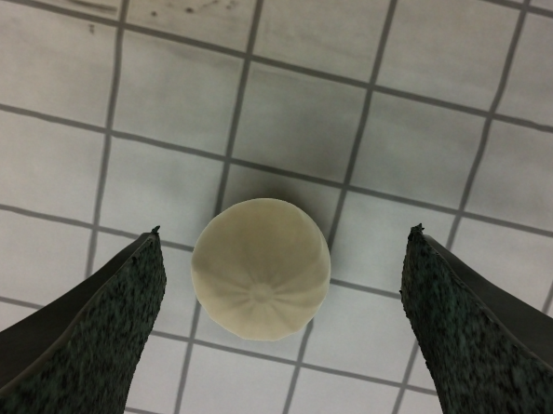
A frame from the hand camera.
<question>How far back from the spot at pixel <524, 322> is the spot at pixel <542, 308> along the optical axis? Answer in a sentence.</question>
<answer>Relative to the camera, the spot at pixel <542, 308> is deeper than the spot at pixel <524, 322> by 3.5 inches.</answer>
<question>Under 3 inches from the camera, the bun at <266, 253>?</question>
<answer>No</answer>
<question>please estimate depth for the spot at pixel <458, 225>
Answer in a sentence.</question>
<answer>Looking through the camera, the spot at pixel <458, 225> is about 6.3 inches away.</answer>
<question>What's the z-distance of the spot at pixel <386, 297> from the camera? Answer in a sentence.</question>
<answer>From the lens, the spot at pixel <386, 297> is about 6.5 inches away.</answer>
<question>Please tell me the depth of the spot at pixel <182, 44> as seen from the camera. Answer in a sentence.</question>
<answer>Relative to the camera, the spot at pixel <182, 44> sits at a depth of 5.8 inches.</answer>
<question>What's the depth to the spot at pixel <249, 182>? Answer in a sentence.</question>
<answer>Measured from the camera, the spot at pixel <249, 182> is 6.3 inches away.</answer>
<question>How far away does the spot at pixel <15, 68> sit from the point where this was shot? Answer in a sentence.</question>
<answer>The camera is separated from the spot at pixel <15, 68> by 6.0 inches.</answer>
